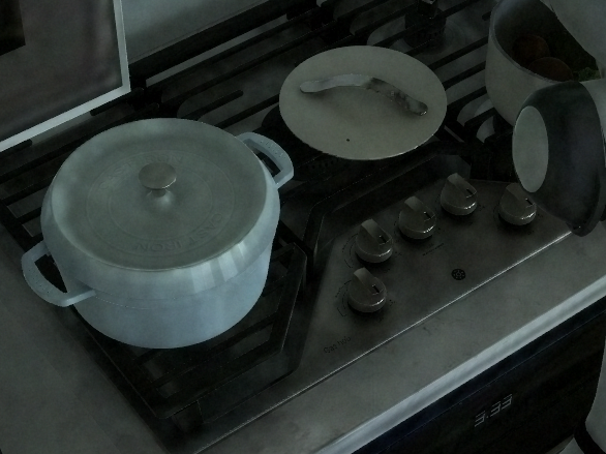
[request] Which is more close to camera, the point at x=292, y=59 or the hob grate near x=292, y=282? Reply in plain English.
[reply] The point at x=292, y=59 and the hob grate near x=292, y=282 differ in depth, and the closer of them is the hob grate near x=292, y=282.
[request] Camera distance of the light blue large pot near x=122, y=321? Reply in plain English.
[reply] The camera sees the light blue large pot near x=122, y=321 at a depth of 1.50 m.
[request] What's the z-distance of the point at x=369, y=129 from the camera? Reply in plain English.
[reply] The camera depth at the point at x=369, y=129 is 1.76 m.
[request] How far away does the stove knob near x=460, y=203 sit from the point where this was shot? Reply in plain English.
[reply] The camera is separated from the stove knob near x=460, y=203 by 1.70 m.
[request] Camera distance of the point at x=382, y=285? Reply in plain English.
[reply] The camera is separated from the point at x=382, y=285 by 1.62 m.
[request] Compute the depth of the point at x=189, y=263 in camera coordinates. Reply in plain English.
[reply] The distance between the lens and the point at x=189, y=263 is 1.46 m.
